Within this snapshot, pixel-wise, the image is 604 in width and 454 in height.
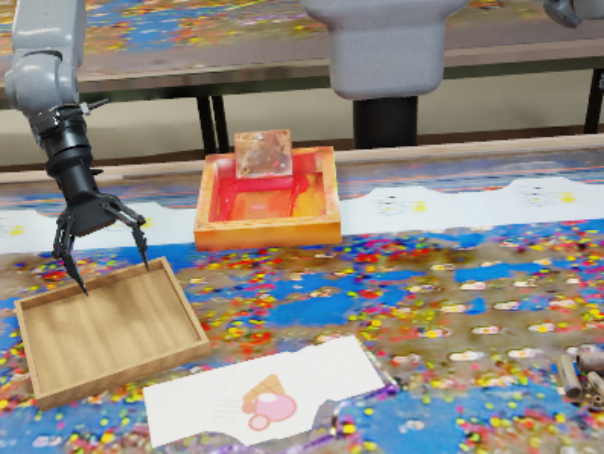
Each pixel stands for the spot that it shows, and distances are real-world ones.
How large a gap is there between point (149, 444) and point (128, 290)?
316mm

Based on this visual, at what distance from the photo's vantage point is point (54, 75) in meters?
1.107

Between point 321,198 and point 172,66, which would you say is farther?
point 172,66

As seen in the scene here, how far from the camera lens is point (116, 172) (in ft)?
5.119

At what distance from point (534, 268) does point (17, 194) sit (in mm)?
958

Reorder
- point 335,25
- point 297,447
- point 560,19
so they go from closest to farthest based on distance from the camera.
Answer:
point 297,447, point 335,25, point 560,19

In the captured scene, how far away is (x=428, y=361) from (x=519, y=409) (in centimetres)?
13.6

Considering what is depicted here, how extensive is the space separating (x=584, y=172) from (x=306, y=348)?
2.146 ft

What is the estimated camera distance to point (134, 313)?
117.6 centimetres

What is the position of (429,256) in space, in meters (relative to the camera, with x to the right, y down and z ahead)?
(0.201, 0.047, 1.257)

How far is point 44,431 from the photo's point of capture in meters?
1.000

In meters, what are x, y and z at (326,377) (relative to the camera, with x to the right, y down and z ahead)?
(0.032, 0.200, 1.049)

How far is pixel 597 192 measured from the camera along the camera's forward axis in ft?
4.516

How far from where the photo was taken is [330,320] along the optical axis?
3.756ft

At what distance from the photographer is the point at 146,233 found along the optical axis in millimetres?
1367

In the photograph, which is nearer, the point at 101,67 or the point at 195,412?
the point at 195,412

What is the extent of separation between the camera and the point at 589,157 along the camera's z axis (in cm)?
147.6

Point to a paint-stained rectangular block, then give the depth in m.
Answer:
(253, 162), 1.459 m
